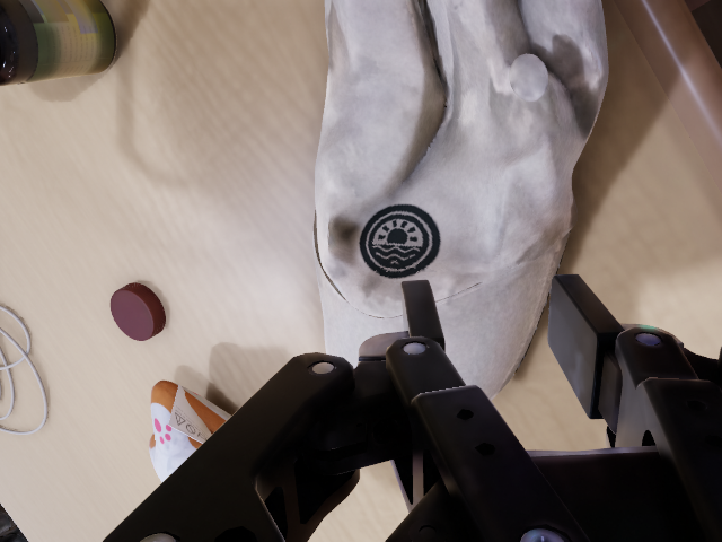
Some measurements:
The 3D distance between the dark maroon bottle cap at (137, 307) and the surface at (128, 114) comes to 129 millimetres.
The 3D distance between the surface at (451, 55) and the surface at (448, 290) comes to 95 millimetres.
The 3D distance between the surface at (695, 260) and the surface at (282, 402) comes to 224 millimetres.
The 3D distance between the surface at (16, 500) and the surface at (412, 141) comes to 606 millimetres.
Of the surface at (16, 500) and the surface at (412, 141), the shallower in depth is the surface at (412, 141).
